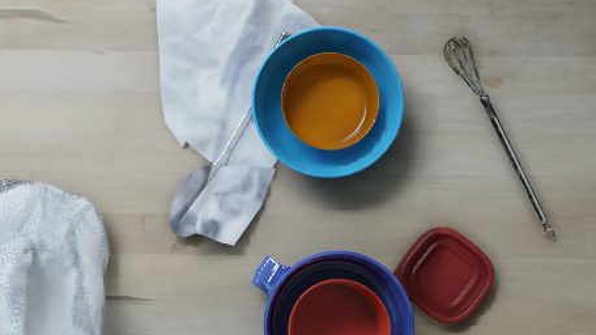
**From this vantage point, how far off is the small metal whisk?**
0.751 metres

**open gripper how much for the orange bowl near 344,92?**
0.077 metres

